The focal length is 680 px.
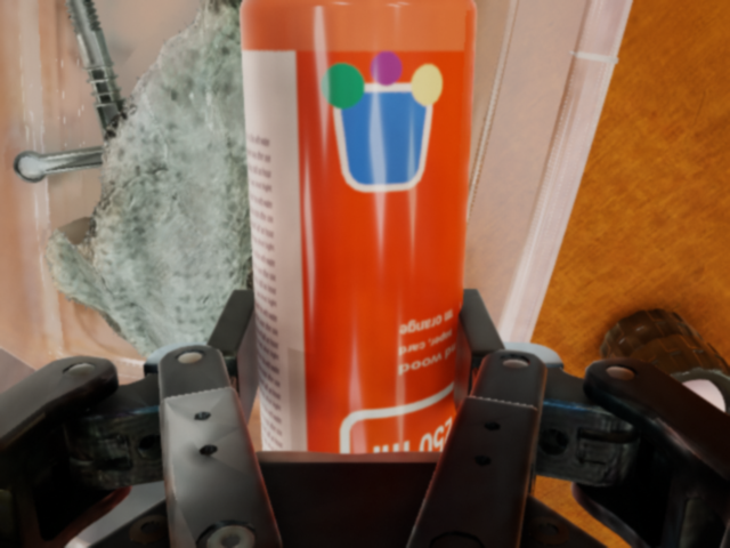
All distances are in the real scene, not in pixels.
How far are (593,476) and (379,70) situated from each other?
0.08m

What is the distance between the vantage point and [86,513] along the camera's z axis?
120 millimetres

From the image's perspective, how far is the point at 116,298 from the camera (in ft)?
1.20

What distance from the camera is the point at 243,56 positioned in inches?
5.43

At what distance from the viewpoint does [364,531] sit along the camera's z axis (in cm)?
8.6

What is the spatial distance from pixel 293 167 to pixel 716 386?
13.42 inches

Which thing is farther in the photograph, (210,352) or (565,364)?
(565,364)

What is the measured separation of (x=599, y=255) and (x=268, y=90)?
314mm

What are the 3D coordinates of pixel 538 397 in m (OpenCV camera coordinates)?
(0.029, 0.021, 0.115)

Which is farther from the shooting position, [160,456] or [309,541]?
[160,456]

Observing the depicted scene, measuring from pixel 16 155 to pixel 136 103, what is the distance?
8.4 cm

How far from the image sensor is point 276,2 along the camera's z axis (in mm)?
124

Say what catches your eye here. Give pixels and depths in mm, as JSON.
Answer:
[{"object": "dark hollow cylinder", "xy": [642, 330], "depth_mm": 403}, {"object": "grey rod", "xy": [91, 45], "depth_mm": 328}]

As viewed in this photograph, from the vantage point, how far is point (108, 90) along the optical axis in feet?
1.11

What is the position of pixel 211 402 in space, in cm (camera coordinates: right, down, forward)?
(-2.3, 1.9, 10.3)

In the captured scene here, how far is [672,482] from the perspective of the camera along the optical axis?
0.346 feet

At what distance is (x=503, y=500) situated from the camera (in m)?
0.08

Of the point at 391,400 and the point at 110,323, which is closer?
the point at 391,400
